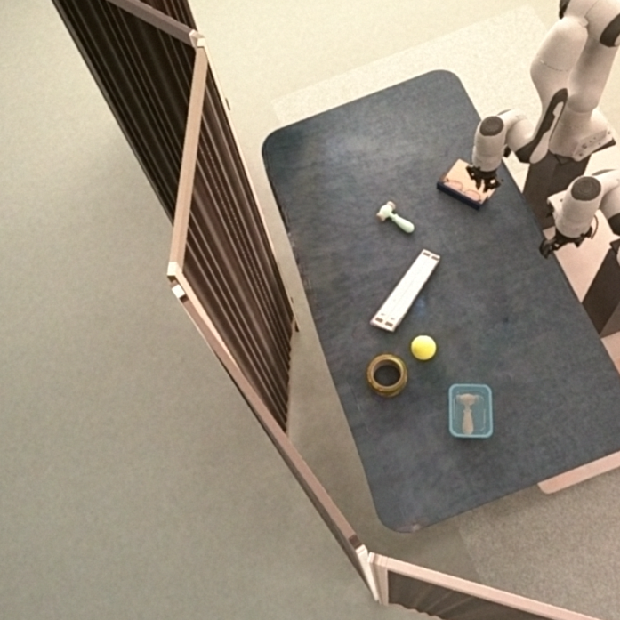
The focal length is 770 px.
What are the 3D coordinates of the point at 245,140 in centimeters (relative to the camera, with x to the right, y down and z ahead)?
(-31.9, -83.0, 379.6)

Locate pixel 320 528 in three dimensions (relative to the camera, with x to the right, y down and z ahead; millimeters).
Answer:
(42, 855, 3015)

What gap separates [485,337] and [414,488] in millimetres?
531

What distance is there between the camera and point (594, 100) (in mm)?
2328

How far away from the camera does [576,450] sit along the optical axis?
228.1 cm

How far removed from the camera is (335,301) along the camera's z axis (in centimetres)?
256.0

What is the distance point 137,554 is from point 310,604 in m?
0.718

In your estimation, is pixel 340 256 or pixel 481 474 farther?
pixel 340 256

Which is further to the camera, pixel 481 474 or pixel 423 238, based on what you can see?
pixel 423 238

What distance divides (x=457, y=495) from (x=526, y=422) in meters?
0.305

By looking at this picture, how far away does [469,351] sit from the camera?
8.003 ft

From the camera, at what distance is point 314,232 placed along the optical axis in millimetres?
2674

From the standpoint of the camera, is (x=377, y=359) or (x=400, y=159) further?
(x=400, y=159)

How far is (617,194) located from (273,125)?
2.203 m

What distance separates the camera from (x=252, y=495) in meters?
3.096

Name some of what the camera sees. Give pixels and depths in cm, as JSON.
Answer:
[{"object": "yellow tape roll", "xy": [379, 390], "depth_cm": 236.7}, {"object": "long white flat bar", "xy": [399, 296], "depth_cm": 251.9}]

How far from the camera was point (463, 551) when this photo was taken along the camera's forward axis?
9.588 ft

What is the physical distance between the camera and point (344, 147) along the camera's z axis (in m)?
2.801
